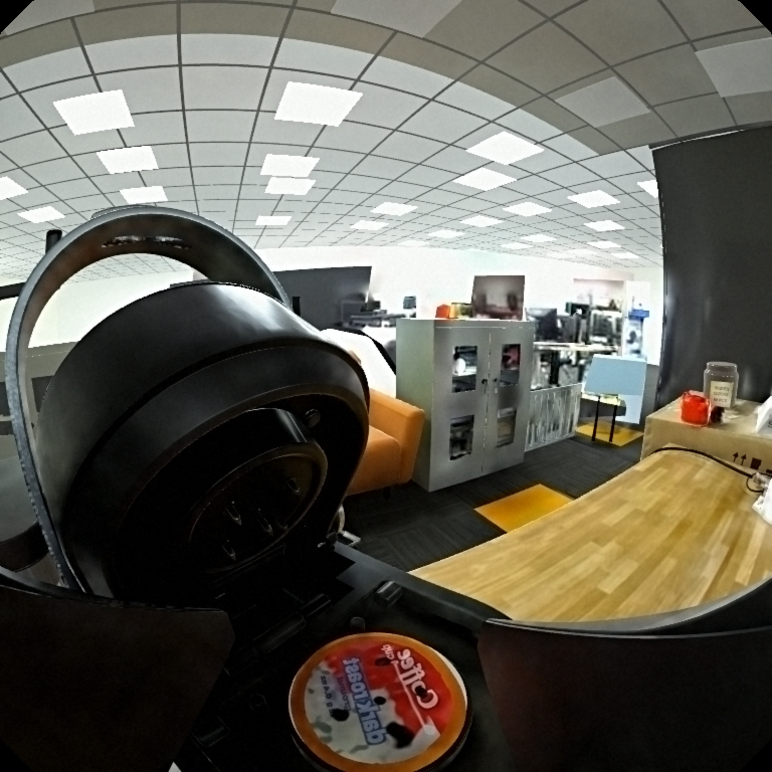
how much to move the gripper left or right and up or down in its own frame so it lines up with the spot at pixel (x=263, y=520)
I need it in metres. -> left: 0.025 metres, up: 0.027 metres
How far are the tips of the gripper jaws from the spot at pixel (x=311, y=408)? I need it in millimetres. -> ~68 millimetres
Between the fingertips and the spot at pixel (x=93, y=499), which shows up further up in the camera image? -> the spot at pixel (x=93, y=499)
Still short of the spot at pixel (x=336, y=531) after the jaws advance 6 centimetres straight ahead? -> yes
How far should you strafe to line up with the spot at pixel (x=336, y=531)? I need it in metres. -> left: 0.015 metres
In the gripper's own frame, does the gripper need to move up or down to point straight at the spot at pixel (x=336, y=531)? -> down
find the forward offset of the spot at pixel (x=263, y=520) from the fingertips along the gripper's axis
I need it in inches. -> ~0.7 inches
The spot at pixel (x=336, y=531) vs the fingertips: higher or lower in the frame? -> higher
